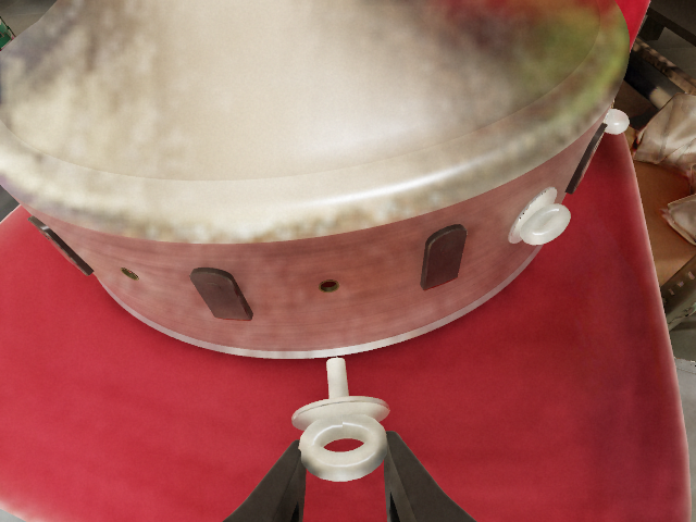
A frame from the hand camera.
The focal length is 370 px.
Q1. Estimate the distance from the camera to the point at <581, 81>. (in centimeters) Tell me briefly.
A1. Roughly 13.9 cm.

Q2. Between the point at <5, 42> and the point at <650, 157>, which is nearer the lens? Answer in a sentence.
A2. The point at <650, 157> sits closer.

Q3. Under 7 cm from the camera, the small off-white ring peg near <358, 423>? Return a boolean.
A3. false

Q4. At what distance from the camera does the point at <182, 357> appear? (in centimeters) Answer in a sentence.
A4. It's roughly 19.0 cm from the lens.

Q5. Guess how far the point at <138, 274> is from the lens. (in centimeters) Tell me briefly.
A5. Maybe 14.6 cm.

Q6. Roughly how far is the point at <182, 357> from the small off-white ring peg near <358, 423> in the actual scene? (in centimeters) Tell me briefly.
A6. Roughly 12.7 cm in a straight line.

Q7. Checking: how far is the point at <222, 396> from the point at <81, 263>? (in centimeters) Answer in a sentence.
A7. That's roughly 8.6 cm.

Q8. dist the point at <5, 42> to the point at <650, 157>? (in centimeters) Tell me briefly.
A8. About 198.1 cm.

